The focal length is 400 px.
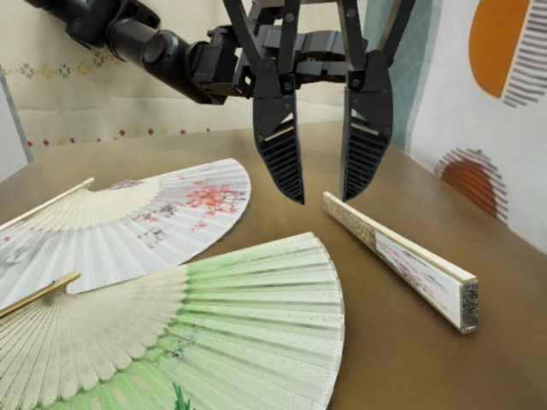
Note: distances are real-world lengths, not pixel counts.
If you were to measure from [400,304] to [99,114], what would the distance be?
80.0 centimetres

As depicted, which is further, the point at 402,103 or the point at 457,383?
the point at 402,103

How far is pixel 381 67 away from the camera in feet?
0.656

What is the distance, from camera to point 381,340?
0.831 ft

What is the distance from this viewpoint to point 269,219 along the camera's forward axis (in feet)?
1.379

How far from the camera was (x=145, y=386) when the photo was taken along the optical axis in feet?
0.704

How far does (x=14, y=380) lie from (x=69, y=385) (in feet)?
0.104

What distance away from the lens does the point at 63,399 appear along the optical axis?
20.9 cm

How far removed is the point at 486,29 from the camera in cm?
41.2

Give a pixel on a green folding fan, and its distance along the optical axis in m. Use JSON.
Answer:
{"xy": [179, 401], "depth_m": 0.190}

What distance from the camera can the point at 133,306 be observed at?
268mm

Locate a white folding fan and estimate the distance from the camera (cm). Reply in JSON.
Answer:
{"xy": [412, 266], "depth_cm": 28.9}

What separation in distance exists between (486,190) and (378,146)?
9.59 inches

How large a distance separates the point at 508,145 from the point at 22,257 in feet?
1.502

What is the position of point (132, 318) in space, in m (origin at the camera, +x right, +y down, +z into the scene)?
(-0.090, 0.073, 0.257)

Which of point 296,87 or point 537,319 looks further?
point 296,87

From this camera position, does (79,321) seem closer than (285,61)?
No

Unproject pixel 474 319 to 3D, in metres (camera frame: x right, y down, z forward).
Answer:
(0.126, 0.072, 0.251)

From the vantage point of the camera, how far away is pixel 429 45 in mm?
527
